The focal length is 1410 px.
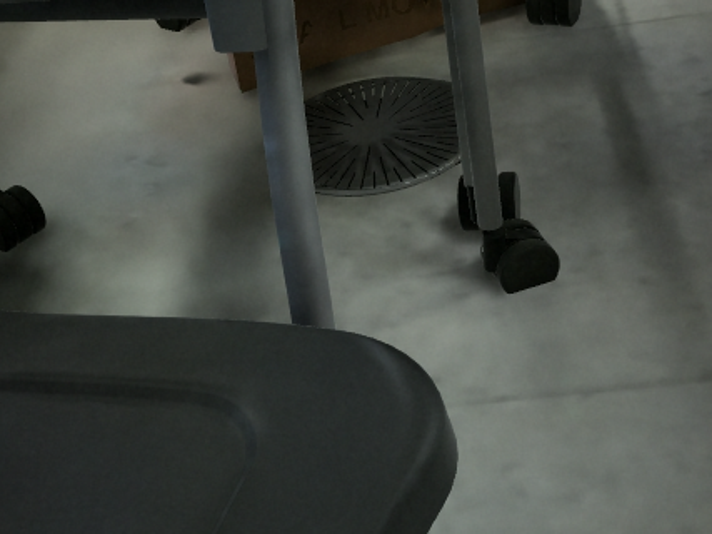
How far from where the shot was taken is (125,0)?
2.055ft

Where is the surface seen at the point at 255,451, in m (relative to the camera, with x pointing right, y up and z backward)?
(-0.039, -0.071, -0.544)

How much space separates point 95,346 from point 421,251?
0.586 metres

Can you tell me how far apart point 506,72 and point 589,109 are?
126 mm

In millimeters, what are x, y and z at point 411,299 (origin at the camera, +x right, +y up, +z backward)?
(44, -26, -1119)

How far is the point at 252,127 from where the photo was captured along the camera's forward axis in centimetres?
141.9

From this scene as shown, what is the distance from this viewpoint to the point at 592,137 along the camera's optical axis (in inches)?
50.78

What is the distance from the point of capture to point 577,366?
101.4 cm

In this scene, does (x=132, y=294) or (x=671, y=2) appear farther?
(x=671, y=2)

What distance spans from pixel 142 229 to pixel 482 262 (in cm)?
32.8

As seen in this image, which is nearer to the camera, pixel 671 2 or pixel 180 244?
pixel 180 244

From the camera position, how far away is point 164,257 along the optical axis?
4.050ft

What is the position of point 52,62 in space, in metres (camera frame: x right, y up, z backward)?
(-0.353, 0.237, -1.644)

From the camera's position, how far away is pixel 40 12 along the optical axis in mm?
640

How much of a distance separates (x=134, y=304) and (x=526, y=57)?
0.515 meters

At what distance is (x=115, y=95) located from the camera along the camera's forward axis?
60.50 inches

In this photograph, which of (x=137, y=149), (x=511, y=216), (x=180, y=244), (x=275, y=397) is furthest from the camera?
(x=137, y=149)

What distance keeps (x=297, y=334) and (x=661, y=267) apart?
568mm

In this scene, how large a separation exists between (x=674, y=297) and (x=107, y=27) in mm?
897

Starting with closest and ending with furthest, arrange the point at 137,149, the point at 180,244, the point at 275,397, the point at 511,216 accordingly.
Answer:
the point at 275,397 < the point at 511,216 < the point at 180,244 < the point at 137,149

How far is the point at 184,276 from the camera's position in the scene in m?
1.204

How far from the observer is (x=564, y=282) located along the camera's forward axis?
1.104m

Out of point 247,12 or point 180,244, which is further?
point 180,244
